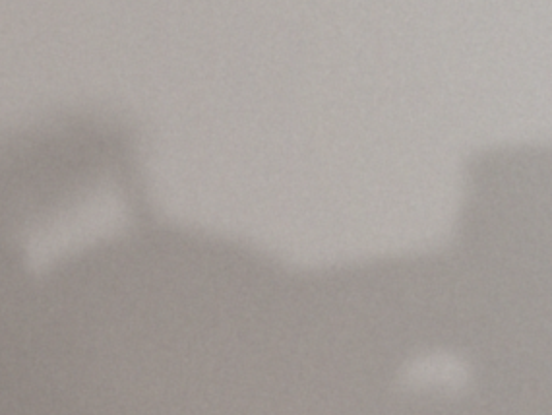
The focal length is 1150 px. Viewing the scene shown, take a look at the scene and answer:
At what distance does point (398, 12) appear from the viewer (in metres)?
0.205

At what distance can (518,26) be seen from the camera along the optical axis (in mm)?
213

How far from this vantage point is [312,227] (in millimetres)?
219

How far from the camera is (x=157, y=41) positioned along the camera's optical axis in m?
0.195

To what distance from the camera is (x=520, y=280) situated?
0.786 ft

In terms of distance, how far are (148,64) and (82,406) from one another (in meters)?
0.067

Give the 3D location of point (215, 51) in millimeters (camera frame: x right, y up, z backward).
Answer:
(-10, 26, -198)

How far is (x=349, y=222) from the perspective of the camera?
0.221 meters

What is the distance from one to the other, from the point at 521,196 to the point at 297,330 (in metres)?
0.053

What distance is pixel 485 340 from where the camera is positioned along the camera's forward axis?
24.4cm

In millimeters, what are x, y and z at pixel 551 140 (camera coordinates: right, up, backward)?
(55, 14, -226)

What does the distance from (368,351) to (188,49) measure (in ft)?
0.249

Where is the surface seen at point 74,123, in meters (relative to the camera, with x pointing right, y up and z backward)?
(-0.033, 0.014, -0.197)

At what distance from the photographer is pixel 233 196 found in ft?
0.692

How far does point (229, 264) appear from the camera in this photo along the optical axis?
0.217 meters
